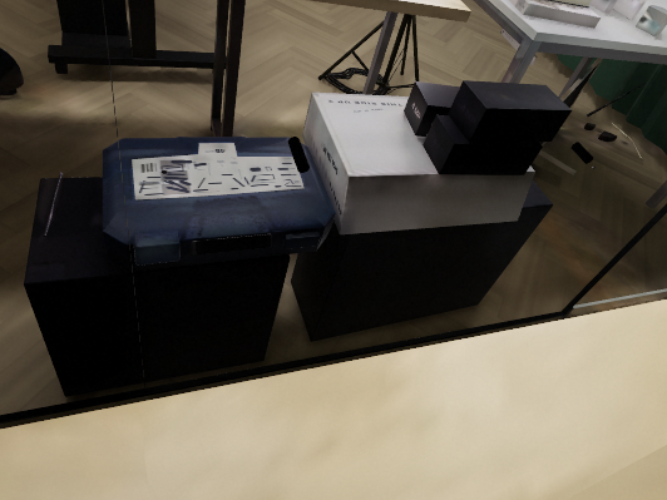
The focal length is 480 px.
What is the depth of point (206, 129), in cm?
168.1
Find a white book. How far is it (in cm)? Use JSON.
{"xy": [559, 8], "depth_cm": 119.1}
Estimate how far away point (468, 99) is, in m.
0.86
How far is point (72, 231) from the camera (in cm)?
79.3
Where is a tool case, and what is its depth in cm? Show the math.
Pixel: (281, 214)
Opposite edges: (103, 205), (329, 200)
Span in pixels = √((329 − 103)² + (205 − 200)²) = 226 px
True span ≈ 37.5 cm
Distance = focal length × true span / span in pixels = 480 × 37.5 / 226 = 79.6 cm
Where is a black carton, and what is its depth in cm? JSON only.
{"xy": [222, 333], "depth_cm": 98.3}
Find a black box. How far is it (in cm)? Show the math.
Pixel: (517, 113)
Opposite edges: (449, 110), (567, 116)
Span in pixels = √((567 − 449)² + (116 − 110)²) = 118 px
True span ≈ 22.6 cm
Distance = focal length × true span / span in pixels = 480 × 22.6 / 118 = 91.9 cm
